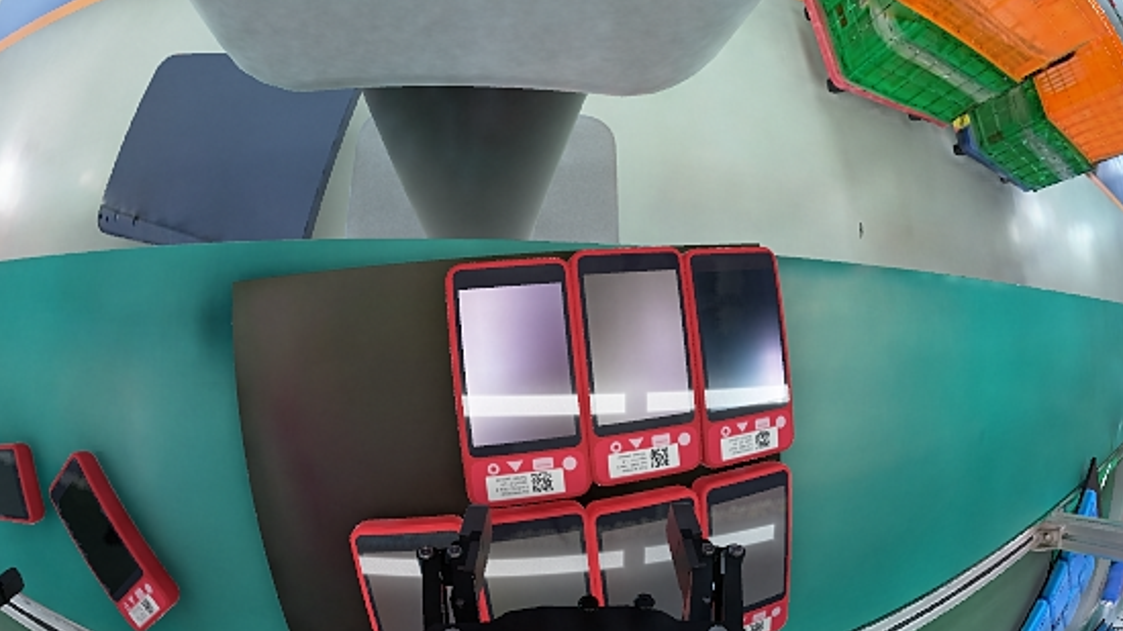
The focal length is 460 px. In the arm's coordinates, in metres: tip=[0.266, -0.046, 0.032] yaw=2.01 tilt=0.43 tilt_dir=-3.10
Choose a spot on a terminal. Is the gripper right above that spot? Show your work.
Terminal: pixel (529, 307)
Going straight down, the gripper lands at: (560, 486)
Gap right in the picture ~ -0.014 m
Gap up in the picture ~ 0.088 m
Picture right, in the arm's axes = (cos(yaw), sin(yaw)) = (cos(2.01), sin(2.01)) = (-0.425, 0.905)
Picture up, in the arm's axes = (-sin(yaw), cos(yaw)) = (-0.905, -0.425)
Move = gap right * picture right + gap up * picture up = -0.014 * (-0.425, 0.905) + 0.088 * (-0.905, -0.425) = (-0.074, -0.050) m
New position = tip + move = (0.266, -0.046) + (-0.074, -0.050) = (0.192, -0.096) m
Length of the move = sqrt((-0.074)**2 + (-0.050)**2) = 0.089 m
Lined up (within 0.02 m)? 0.089 >= 0.02, so no
